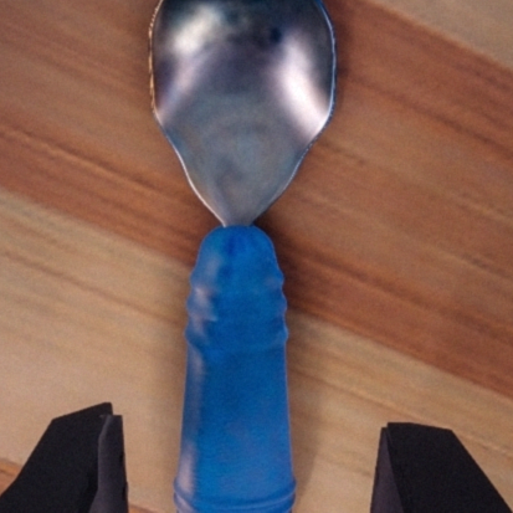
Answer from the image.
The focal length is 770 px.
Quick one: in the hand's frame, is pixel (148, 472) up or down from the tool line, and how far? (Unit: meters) 0.023 m down
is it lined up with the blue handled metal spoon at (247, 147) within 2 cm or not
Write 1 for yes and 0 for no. 0
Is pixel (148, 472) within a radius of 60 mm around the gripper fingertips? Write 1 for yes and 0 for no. 1
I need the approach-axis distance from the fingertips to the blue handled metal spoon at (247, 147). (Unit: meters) Roughly 0.026 m
